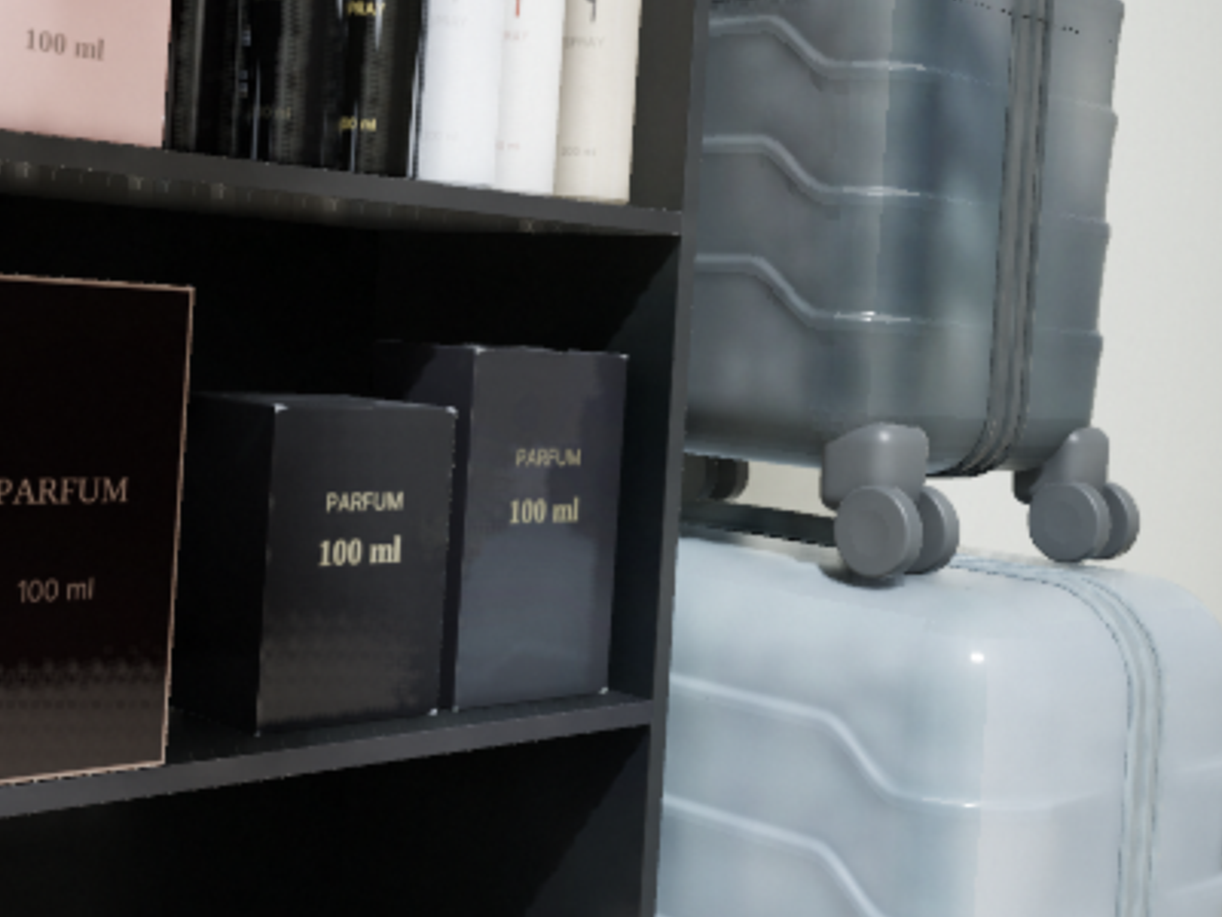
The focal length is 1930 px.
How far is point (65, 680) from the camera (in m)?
0.78
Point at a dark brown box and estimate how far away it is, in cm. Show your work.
Position in the image: (59, 484)
Edge pixels: (0, 785), (32, 275)
Apparent size = √((32 - 0)² + (785 - 275)²) = 511 px
Physical size ≈ 20.1 cm
Depth = focal length · physical size / apparent size = 1930 · 20.1 / 511 = 75.9 cm
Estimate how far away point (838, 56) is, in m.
1.02
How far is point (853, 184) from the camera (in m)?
1.01
